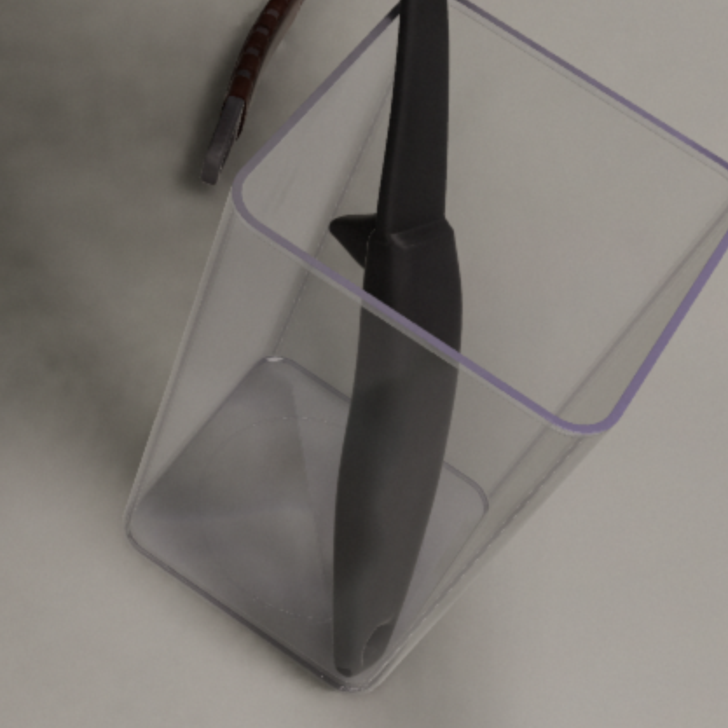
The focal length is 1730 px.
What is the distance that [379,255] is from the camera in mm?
460

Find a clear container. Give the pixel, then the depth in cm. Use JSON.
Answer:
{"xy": [370, 521], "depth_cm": 44.9}

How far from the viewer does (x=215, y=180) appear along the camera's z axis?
1.998 ft

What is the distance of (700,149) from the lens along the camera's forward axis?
453mm

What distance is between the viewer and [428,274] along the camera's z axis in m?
0.465
